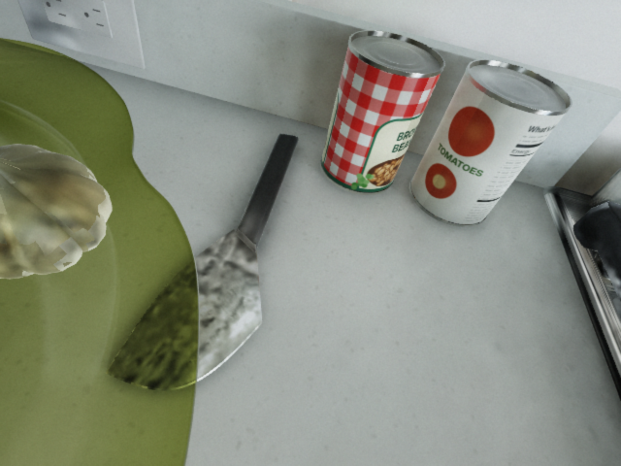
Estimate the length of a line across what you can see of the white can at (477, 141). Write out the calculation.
Real size ≈ 6.9 cm
Edge pixels: (440, 123), (524, 165)
Apparent size = √((524 − 440)² + (165 − 123)²) = 94 px
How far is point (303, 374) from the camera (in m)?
0.20
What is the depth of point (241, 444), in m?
0.17
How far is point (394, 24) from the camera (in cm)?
31.7
